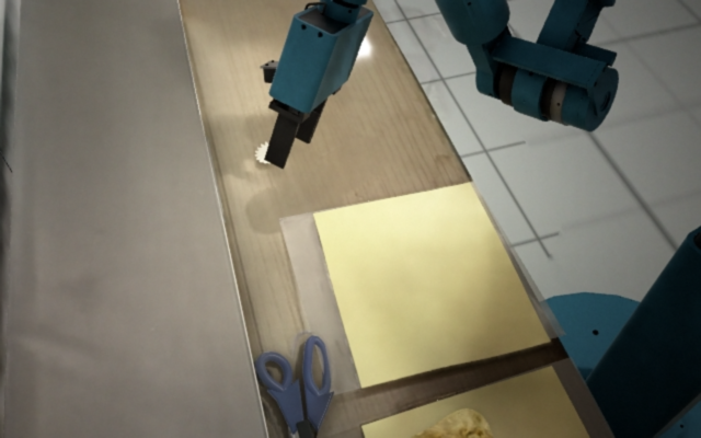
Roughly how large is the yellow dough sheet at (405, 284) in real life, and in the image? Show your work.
Physical size ≈ 21.0 cm
Edges: (337, 303), (509, 257)
Size in pixels = √((509 − 337)² + (303 − 257)²) = 178 px
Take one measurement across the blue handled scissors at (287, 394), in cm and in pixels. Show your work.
Physical size ≈ 8.0 cm
Edges: (266, 351), (300, 421)
Size in pixels = √((300 − 266)² + (421 − 351)²) = 78 px
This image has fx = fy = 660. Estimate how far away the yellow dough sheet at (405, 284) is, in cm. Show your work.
Distance = focal length × physical size ÷ size in pixels = 660 × 21.0 ÷ 178 = 77.9 cm
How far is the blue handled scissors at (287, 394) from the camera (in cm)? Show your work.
Distance = focal length × physical size ÷ size in pixels = 660 × 8.0 ÷ 78 = 67.7 cm
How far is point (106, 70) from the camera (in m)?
0.718
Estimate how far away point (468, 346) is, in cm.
70.3
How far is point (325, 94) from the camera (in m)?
0.684
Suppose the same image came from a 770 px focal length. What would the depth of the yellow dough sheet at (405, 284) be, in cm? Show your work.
Distance = focal length × physical size ÷ size in pixels = 770 × 21.0 ÷ 178 = 90.8 cm
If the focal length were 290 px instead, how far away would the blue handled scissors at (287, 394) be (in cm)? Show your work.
Distance = focal length × physical size ÷ size in pixels = 290 × 8.0 ÷ 78 = 29.7 cm
